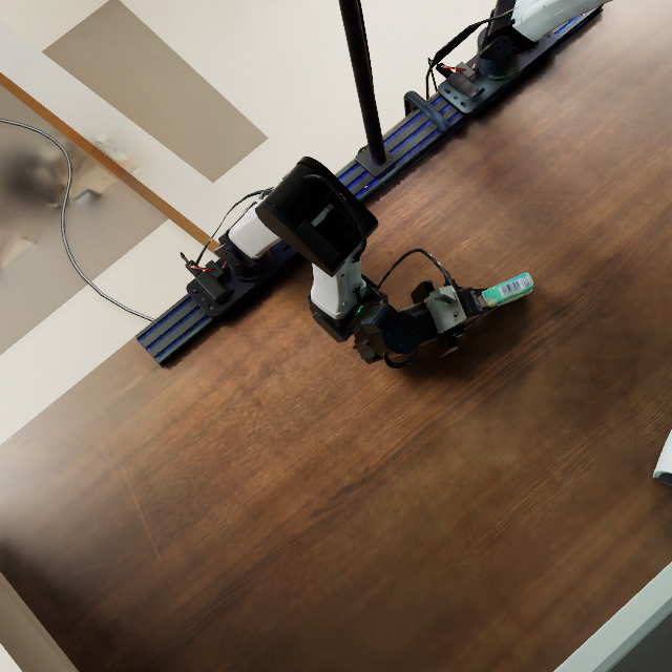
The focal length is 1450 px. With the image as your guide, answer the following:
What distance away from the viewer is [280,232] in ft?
5.815

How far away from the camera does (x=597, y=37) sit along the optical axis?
2.270 meters

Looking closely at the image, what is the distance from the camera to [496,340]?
2070 mm

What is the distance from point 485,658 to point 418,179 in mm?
733

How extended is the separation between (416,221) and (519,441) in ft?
1.252

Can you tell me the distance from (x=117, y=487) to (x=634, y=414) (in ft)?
2.396

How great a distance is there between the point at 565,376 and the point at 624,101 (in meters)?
0.469

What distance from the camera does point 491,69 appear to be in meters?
2.198

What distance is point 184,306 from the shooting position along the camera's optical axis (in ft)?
6.994

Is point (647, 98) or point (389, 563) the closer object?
point (389, 563)

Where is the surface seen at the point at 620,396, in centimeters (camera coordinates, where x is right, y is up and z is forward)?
(39.6, -8.4, 201.6)

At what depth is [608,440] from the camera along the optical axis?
1990mm

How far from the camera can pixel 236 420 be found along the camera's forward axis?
2060 mm

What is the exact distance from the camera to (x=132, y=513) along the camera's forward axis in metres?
2.017

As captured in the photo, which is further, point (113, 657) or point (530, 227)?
point (530, 227)

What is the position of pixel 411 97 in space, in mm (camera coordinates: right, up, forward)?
(115, 365, 2212)
